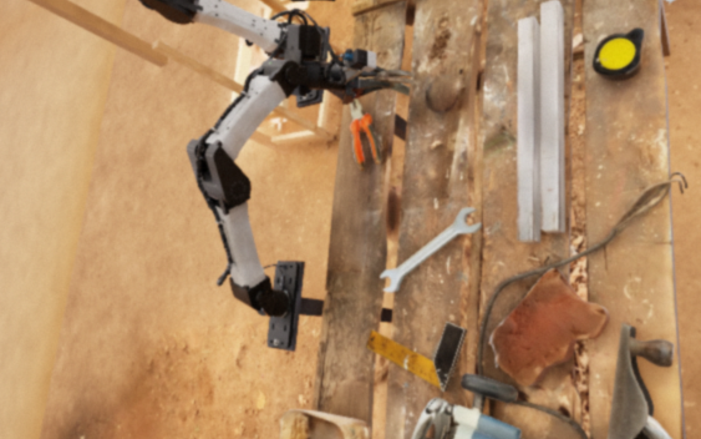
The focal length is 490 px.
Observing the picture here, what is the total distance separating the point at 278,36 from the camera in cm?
114.1

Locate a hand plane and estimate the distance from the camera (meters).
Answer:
(644, 430), 0.687 meters

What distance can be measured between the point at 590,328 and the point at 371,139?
592mm

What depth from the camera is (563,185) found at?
85.9 centimetres

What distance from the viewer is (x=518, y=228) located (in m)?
0.858

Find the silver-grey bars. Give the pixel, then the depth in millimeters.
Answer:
[553,218], 828 millimeters

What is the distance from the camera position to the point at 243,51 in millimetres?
2288

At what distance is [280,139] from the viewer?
2.353 metres

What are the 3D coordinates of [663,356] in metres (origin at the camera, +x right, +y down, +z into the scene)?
(0.436, 0.191, 0.700)

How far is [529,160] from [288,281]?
1.983 ft

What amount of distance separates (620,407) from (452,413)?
25.3 cm

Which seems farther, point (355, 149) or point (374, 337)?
point (355, 149)

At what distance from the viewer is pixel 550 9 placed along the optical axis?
35.72 inches

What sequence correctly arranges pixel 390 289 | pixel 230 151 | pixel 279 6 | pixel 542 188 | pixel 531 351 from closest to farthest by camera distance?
pixel 531 351 → pixel 542 188 → pixel 230 151 → pixel 390 289 → pixel 279 6

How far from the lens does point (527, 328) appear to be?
797mm

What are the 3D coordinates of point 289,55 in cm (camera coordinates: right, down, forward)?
(-12.6, -33.7, 100.4)

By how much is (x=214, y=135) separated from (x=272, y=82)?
5.95 inches

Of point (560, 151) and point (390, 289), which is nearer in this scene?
point (560, 151)

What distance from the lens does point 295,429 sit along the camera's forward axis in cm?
104.0
